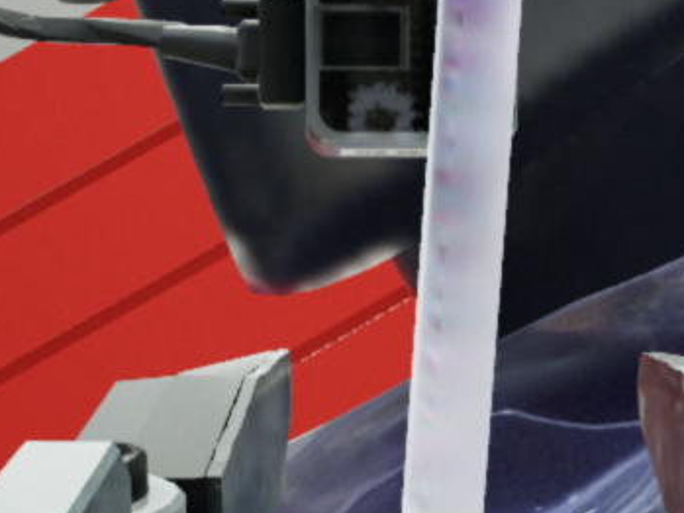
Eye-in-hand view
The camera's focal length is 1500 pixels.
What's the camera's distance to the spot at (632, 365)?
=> ~686 mm.
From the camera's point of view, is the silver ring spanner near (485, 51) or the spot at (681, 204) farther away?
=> The spot at (681, 204).
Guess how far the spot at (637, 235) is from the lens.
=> ~806 mm.
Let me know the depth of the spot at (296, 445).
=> ~1026 mm.
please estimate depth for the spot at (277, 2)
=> ~303 mm.
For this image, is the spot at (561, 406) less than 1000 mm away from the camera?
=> Yes.
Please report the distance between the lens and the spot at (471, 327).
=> ~168 mm.
